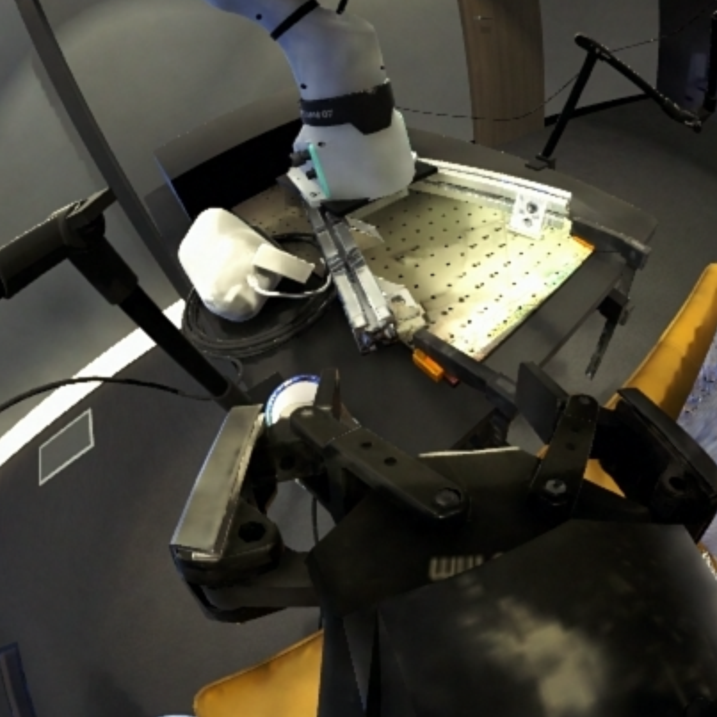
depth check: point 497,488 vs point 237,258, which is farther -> point 237,258
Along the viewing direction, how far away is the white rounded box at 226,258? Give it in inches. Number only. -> 13.3
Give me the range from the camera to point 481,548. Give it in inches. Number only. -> 2.5
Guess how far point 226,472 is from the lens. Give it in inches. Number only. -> 3.2
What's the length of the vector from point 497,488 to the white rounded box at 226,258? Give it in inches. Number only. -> 13.1
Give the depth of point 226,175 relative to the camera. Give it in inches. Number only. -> 22.6
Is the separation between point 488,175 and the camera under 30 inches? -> Yep.
